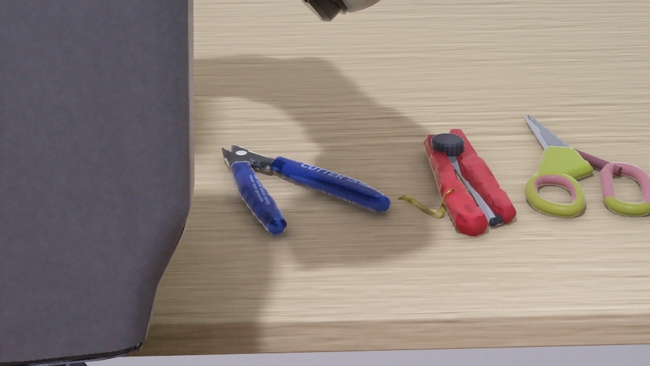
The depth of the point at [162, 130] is 1037mm.
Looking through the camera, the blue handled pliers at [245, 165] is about 1412mm away.
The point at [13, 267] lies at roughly 1045mm from the camera.
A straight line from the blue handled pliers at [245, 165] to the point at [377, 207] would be 101mm long.
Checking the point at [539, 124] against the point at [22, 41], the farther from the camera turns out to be the point at [539, 124].
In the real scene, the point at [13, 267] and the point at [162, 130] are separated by 100mm, point to point.
